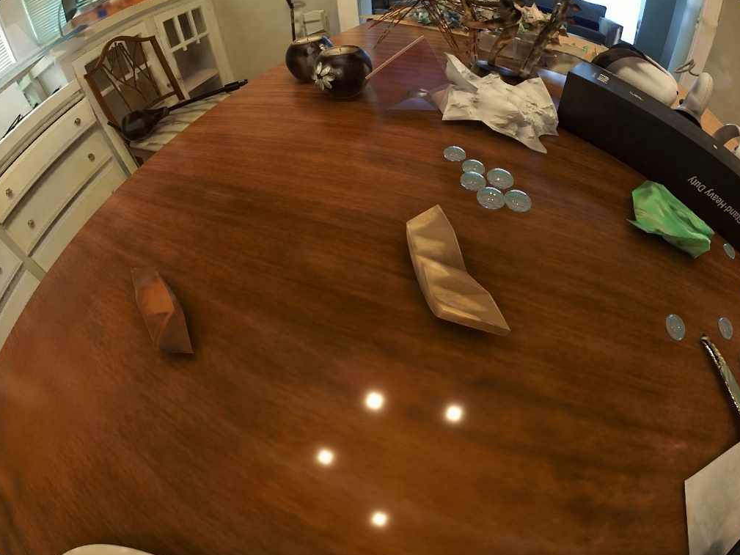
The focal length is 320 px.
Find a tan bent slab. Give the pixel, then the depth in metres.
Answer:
[440, 263], 0.164 metres

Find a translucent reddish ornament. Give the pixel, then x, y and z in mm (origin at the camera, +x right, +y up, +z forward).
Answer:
(414, 75), at (41, 188, 255)

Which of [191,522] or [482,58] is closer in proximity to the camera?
[191,522]

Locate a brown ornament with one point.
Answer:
(483, 69)

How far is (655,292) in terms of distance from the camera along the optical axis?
0.524 feet

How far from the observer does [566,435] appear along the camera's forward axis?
0.121 metres

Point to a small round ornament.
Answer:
(352, 80)

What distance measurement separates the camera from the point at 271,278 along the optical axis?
0.600ft

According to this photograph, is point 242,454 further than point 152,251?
No

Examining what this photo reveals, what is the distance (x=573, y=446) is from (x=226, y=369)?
0.179 meters

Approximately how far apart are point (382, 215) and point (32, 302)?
0.340 meters

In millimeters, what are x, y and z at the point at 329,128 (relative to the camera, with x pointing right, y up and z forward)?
(-38, 141, 279)

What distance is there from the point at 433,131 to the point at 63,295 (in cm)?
36.4

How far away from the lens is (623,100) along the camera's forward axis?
0.203 metres

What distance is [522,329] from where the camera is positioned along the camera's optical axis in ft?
0.509

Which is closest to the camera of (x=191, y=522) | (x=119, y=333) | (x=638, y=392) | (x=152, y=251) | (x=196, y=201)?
(x=191, y=522)

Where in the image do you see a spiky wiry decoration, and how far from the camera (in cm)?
(454, 40), 41.6 cm

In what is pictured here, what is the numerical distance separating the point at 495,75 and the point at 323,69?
0.622ft

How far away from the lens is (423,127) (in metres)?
0.272

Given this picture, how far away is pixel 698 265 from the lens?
16.9cm

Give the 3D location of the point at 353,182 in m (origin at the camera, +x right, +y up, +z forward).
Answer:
(-0.012, 0.070, 0.228)

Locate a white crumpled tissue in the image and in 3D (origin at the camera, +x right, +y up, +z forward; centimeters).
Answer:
[474,94], at (10.0, 17.5, 26.1)

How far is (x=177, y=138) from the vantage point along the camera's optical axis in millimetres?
307
